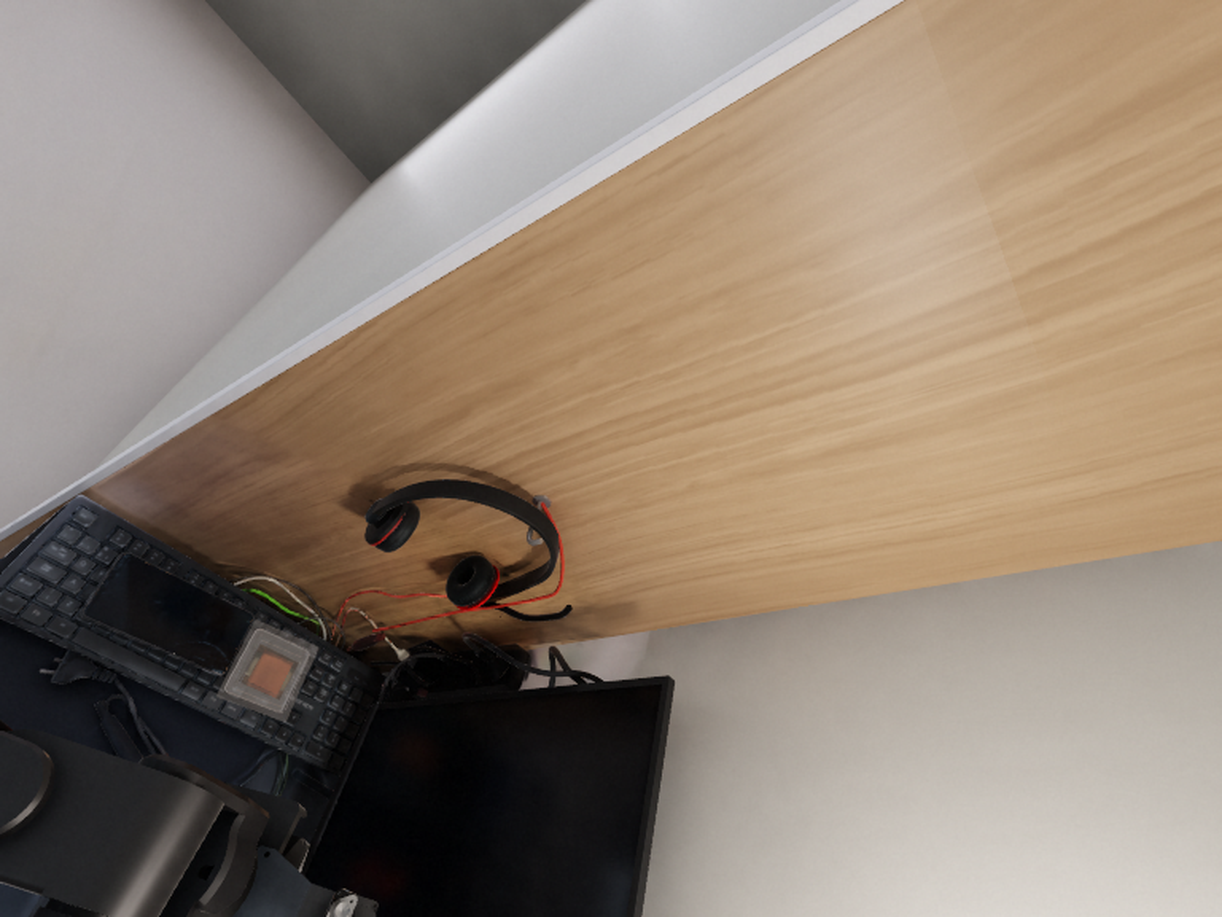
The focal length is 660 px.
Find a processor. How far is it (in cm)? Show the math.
Location: (268, 651)
Endpoints: (235, 657), (300, 686)
Apparent size = sqrt((300 - 235)**2 + (686 - 657)**2) = 71 px
True size ~ 8.3 cm
Depth = focal length * true size / apparent size = 660 * 8.3 / 71 = 77.2 cm
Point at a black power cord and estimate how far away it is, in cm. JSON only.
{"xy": [73, 666], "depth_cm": 65.5}
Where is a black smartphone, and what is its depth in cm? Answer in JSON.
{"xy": [169, 610], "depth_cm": 71.3}
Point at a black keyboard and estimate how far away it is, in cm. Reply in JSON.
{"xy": [72, 558], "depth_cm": 67.1}
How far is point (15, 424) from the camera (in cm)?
128.1
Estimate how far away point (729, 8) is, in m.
0.535
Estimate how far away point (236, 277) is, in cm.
173.2
